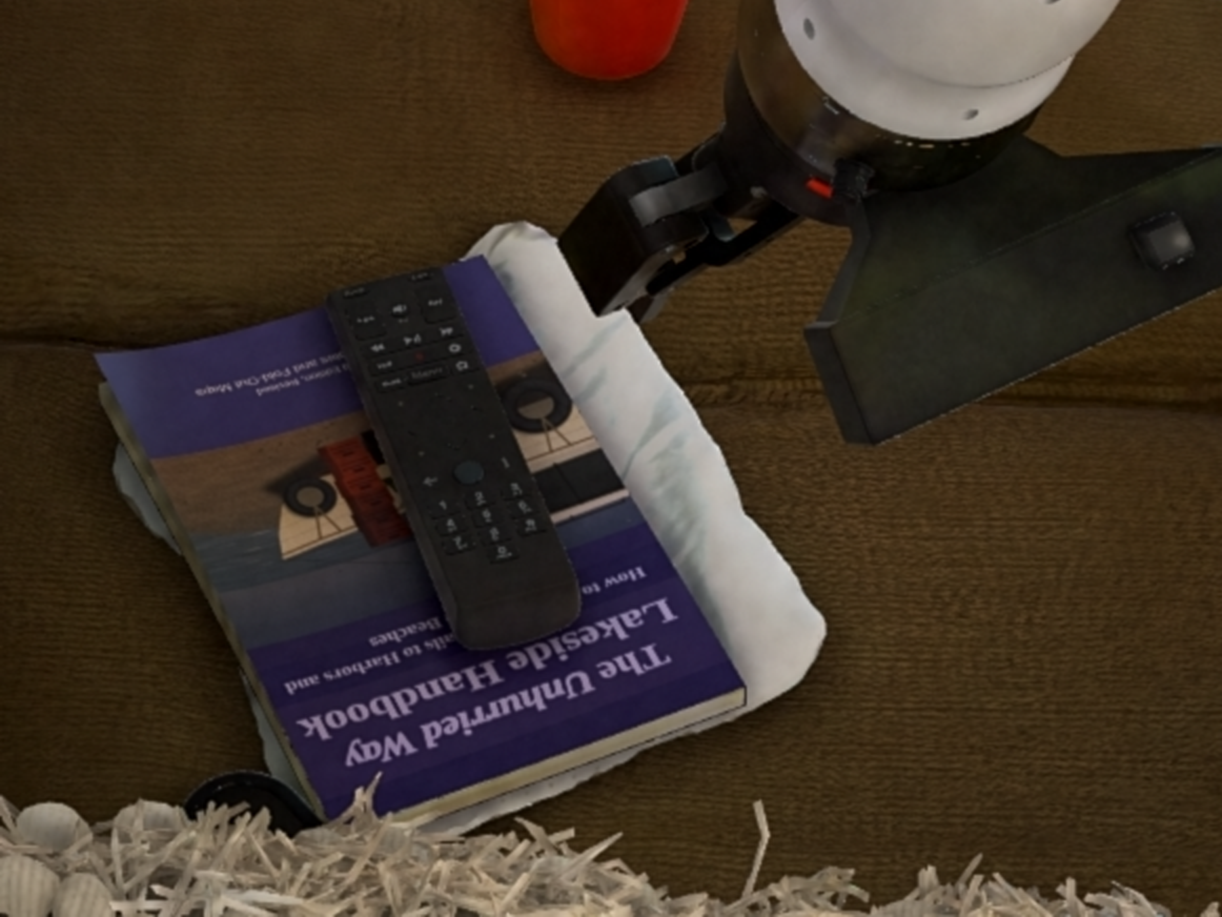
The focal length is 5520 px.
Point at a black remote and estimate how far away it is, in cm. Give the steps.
Pixel: (459, 421)
Endpoints: (393, 481), (514, 433)
Apparent span = √((514 - 393)² + (481 - 433)²) = 130 px
True span ≈ 4.6 cm
Distance from the camera = focal length · true span / apparent span = 5520 · 4.6 / 130 = 195.3 cm
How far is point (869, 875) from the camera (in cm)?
187.8
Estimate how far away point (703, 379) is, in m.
2.073
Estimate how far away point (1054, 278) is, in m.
1.547
